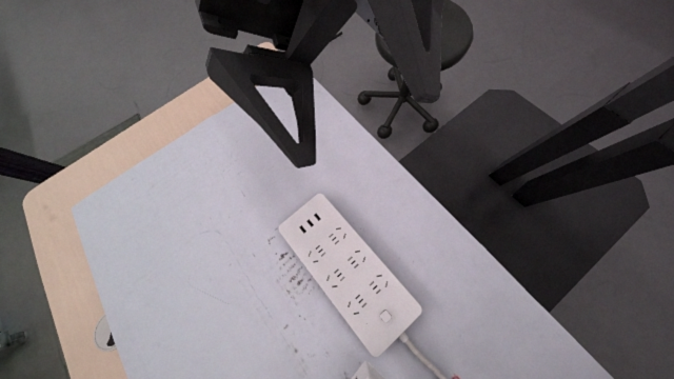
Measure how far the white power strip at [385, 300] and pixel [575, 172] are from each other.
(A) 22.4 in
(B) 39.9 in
(A) 22.4 in

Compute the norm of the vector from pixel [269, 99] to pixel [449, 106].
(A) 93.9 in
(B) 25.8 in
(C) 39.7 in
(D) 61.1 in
(C) 39.7 in

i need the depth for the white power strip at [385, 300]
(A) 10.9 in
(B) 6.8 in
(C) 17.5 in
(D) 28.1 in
(A) 10.9 in

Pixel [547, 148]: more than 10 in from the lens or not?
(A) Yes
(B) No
(A) Yes

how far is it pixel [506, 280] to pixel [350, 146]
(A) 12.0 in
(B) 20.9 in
(A) 12.0 in

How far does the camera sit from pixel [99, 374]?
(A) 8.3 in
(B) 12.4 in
(B) 12.4 in

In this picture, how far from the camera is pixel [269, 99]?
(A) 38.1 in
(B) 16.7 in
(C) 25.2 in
(B) 16.7 in

